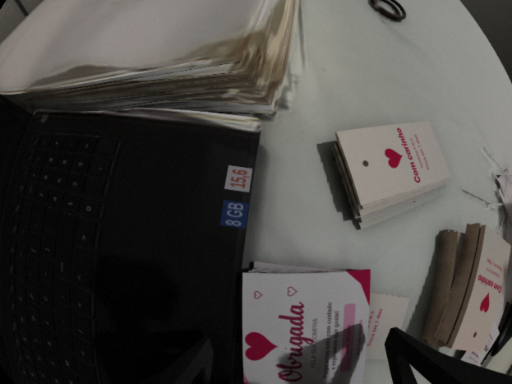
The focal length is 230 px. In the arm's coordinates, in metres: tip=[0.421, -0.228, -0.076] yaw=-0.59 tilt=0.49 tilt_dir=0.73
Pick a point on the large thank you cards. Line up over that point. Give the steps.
Large thank you cards: at (314, 328)
Going straight down, the gripper lands at: (296, 339)
Error right in the picture: about 0.009 m
Error up in the picture: about 0.006 m
Picture right, in the arm's axes = (cos(yaw), sin(yaw)) = (cos(-0.59), sin(-0.59)) = (0.831, -0.556)
Picture up, in the arm's axes = (-sin(yaw), cos(yaw)) = (0.556, 0.831)
Move = error right * picture right + error up * picture up = 0.009 * (0.831, -0.556) + 0.006 * (0.556, 0.831) = (0.011, 0.000) m
New position = tip + move = (0.421, -0.228) + (0.011, 0.000) = (0.432, -0.228) m
Distance to move = sqrt(0.011^2 + 0.000^2) = 0.011 m
Lined up before the move (within 0.02 m)? 0.011 < 0.02, so yes
